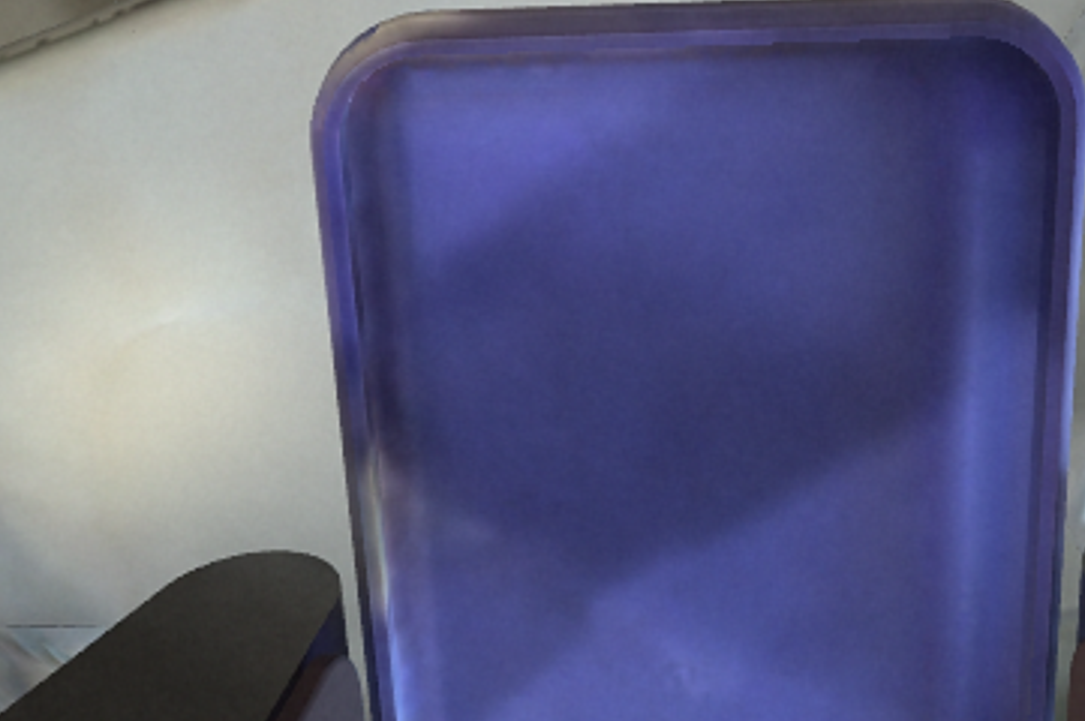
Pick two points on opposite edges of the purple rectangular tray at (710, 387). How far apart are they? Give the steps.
Real span ~ 7.8 cm
Edges: (336, 387), (1072, 387)
Apparent span = 1072 - 336 = 736 px
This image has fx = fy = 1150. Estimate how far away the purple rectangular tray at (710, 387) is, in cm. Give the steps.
Distance = focal length * real span / apparent span = 1150 * 7.8 / 736 = 12.2 cm
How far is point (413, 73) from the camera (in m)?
0.121
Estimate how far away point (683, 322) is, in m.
0.128
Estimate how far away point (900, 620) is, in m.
0.137
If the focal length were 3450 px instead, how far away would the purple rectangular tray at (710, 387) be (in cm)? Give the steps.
Distance = focal length * real span / apparent span = 3450 * 7.8 / 736 = 36.6 cm
